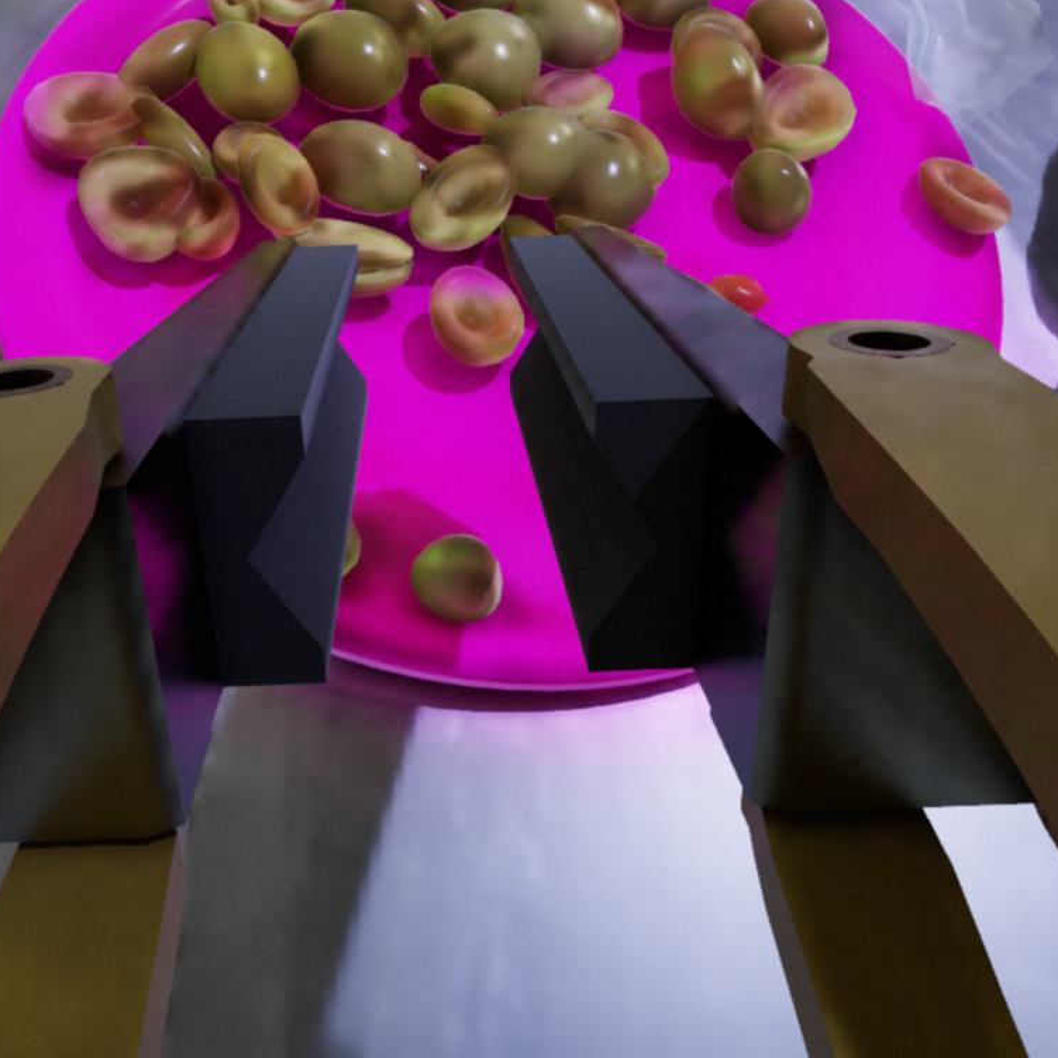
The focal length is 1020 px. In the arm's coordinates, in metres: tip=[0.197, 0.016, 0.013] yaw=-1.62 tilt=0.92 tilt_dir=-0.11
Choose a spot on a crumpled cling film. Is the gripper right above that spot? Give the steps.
Crumpled cling film: at (975, 44)
Spot straight below the gripper: (421, 467)
Gap right in the image ≈ 0.105 m
Gap up in the image ≈ 0.083 m
Image right, in the arm's axes = (cos(yaw), sin(yaw)) = (cos(-1.62), sin(-1.62)) = (-0.049, -0.999)
Image up, in the arm's axes = (-sin(yaw), cos(yaw)) = (0.999, -0.049)
Move = gap right · image right + gap up · image up = 0.105 · (-0.049, -0.999) + 0.083 · (0.999, -0.049) = (0.078, -0.109) m
Target = tip + move = (0.197, 0.016) + (0.078, -0.109) = (0.275, -0.093) m
Length of the move = √(0.078² + (-0.109)²) = 0.134 m
Lined up (within 0.02 m)? 0.134 ≥ 0.02, so no
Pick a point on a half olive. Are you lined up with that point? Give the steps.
Half olive: at (489, 310)
Spot straight below the gripper: (421, 467)
Gap right in the image ≈ 0.012 m
Gap up in the image ≈ 0.026 m
Image right, in the arm's axes = (cos(yaw), sin(yaw)) = (cos(-1.62), sin(-1.62)) = (-0.049, -0.999)
Image up, in the arm's axes = (-sin(yaw), cos(yaw)) = (0.999, -0.049)
Move = gap right · image right + gap up · image up = 0.012 · (-0.049, -0.999) + 0.026 · (0.999, -0.049) = (0.025, -0.013) m
Target = tip + move = (0.197, 0.016) + (0.025, -0.013) = (0.222, 0.003) m
Length of the move = √(0.025² + (-0.013)²) = 0.028 m
Lined up (within 0.02 m)? 0.028 ≥ 0.02, so no
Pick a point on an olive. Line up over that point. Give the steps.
Olive: at (254, 55)
Spot straight below the gripper: (421, 467)
Gap right in the image ≈ -0.028 m
Gap up in the image ≈ 0.072 m
Image right, in the arm's axes = (cos(yaw), sin(yaw)) = (cos(-1.62), sin(-1.62)) = (-0.049, -0.999)
Image up, in the arm's axes = (-sin(yaw), cos(yaw)) = (0.999, -0.049)
Move = gap right · image right + gap up · image up = -0.028 · (-0.049, -0.999) + 0.072 · (0.999, -0.049) = (0.073, 0.024) m
Target = tip + move = (0.197, 0.016) + (0.073, 0.024) = (0.270, 0.040) m
Length of the move = √(0.073² + 0.024²) = 0.077 m
Lined up to begin with (within 0.02 m)? 0.077 ≥ 0.02, so no
